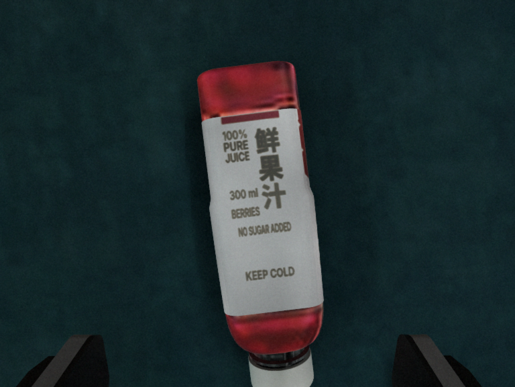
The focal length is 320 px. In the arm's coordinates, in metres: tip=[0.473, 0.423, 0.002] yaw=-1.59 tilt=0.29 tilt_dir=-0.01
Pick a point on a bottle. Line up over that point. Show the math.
Bottle: at (279, 327)
Spot straight below the gripper: (254, 280)
Offset right in the image ≈ 0.013 m
Offset up in the image ≈ -0.026 m
Image right, in the arm's axes = (cos(yaw), sin(yaw)) = (cos(-1.59), sin(-1.59)) = (-0.019, -1.000)
Image up, in the arm's axes = (-sin(yaw), cos(yaw)) = (1.000, -0.019)
Move = offset right * image right + offset up * image up = 0.013 * (-0.019, -1.000) + (-0.026) * (1.000, -0.019) = (-0.026, -0.013) m
New position = tip + move = (0.473, 0.423) + (-0.026, -0.013) = (0.447, 0.410) m
Distance to move = sqrt((-0.026)^2 + (-0.013)^2) = 0.029 m
Lined up before the move (within 0.02 m)? 0.029 >= 0.02, so no
